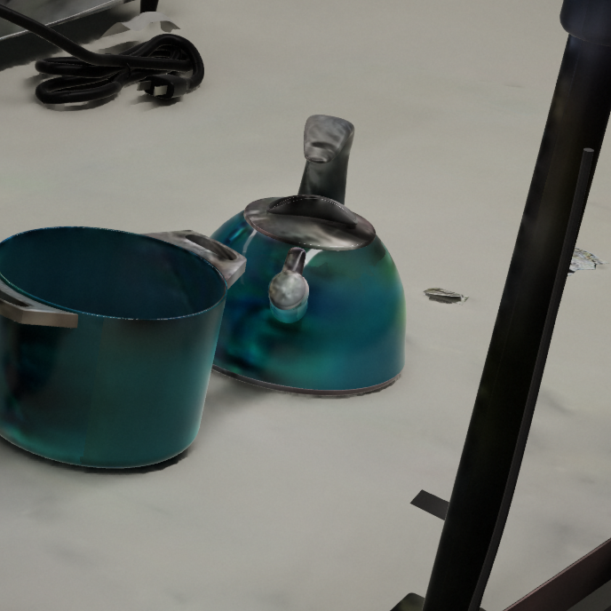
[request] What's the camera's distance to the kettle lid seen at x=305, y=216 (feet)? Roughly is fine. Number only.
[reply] 4
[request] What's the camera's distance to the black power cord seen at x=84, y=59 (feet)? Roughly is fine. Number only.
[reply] 5
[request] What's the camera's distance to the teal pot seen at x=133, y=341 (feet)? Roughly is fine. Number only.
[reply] 4
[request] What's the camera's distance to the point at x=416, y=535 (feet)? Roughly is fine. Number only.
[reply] 4
